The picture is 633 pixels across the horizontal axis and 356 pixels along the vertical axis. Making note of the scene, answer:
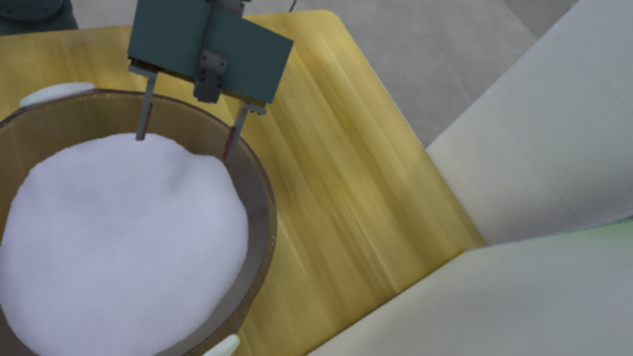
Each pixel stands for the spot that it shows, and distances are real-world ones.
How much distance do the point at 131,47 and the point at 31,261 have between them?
28.4 cm

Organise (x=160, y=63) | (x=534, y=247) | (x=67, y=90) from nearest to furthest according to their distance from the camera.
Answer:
(x=160, y=63) < (x=67, y=90) < (x=534, y=247)

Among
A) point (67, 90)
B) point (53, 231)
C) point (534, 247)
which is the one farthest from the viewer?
point (534, 247)

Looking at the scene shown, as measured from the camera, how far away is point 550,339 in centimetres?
28.9

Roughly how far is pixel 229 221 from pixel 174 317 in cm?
13.5

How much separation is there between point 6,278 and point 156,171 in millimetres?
202

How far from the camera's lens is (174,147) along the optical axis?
52.5 cm

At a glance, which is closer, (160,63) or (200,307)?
(160,63)

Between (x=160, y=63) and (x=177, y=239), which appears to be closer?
(x=160, y=63)

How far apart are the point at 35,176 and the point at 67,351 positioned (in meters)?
0.23

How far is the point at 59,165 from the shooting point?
47.1cm

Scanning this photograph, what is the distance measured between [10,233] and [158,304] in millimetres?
199

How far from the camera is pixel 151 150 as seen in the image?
0.50 metres

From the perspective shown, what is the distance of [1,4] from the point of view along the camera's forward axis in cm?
69.9

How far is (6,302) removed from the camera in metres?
0.40

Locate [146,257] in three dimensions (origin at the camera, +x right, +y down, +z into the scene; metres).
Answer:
(-0.217, 0.102, 0.445)

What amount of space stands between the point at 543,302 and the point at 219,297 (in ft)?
1.25

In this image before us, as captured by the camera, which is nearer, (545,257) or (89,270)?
(89,270)

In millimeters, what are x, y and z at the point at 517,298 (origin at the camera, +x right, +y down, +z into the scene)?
(227, 136, 394)

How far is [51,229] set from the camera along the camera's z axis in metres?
0.42

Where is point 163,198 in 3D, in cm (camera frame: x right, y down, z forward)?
(-20.8, 2.8, 47.4)

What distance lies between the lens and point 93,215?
0.45 meters

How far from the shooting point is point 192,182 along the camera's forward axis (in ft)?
1.57
